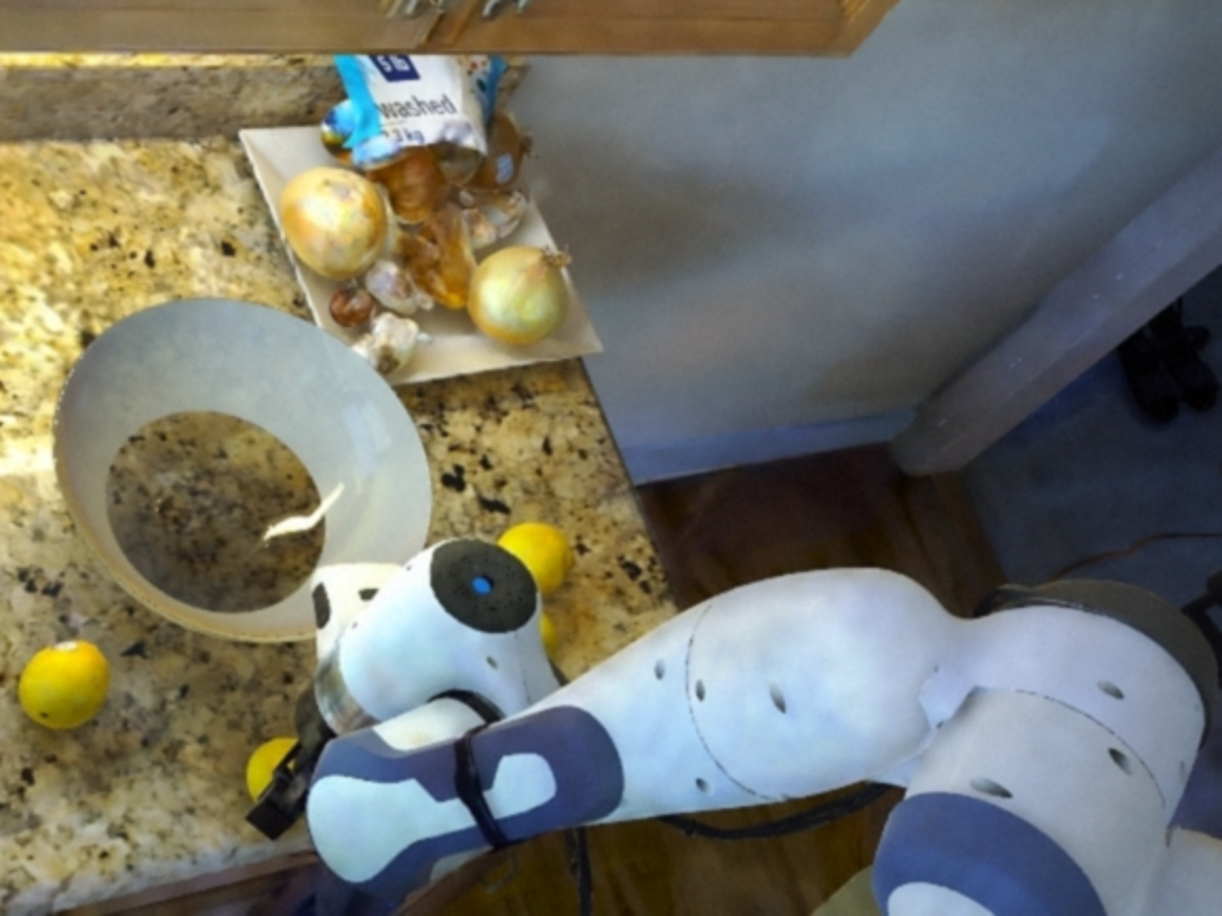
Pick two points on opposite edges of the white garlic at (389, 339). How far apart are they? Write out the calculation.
True size: about 4.4 cm
Opposite edges: (371, 323), (410, 358)
Size in pixels = sqrt((410 - 371)^2 + (358 - 323)^2) = 52 px
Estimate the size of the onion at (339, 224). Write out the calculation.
True size: about 9.5 cm
Opposite edges: (283, 193), (381, 248)
Size in pixels = sqrt((381 - 283)^2 + (248 - 193)^2) = 112 px
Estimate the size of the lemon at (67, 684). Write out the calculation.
True size: about 6.2 cm
Opposite edges: (18, 684), (109, 684)
Size in pixels = 109 - 18 = 91 px
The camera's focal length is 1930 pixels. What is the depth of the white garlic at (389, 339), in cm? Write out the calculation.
Depth = focal length * true size / size in pixels = 1930 * 4.4 / 52 = 163.3 cm
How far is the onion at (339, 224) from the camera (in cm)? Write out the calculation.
Depth = focal length * true size / size in pixels = 1930 * 9.5 / 112 = 163.7 cm
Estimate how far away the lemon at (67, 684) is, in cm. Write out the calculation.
Depth = focal length * true size / size in pixels = 1930 * 6.2 / 91 = 131.5 cm
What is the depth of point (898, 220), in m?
2.491
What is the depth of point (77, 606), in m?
1.435
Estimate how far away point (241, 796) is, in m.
1.417
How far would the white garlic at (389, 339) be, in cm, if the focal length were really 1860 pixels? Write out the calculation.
Depth = focal length * true size / size in pixels = 1860 * 4.4 / 52 = 157.4 cm
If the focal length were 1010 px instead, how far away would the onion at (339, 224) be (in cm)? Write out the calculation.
Depth = focal length * true size / size in pixels = 1010 * 9.5 / 112 = 85.7 cm
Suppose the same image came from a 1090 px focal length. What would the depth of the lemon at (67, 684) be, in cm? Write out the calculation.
Depth = focal length * true size / size in pixels = 1090 * 6.2 / 91 = 74.3 cm
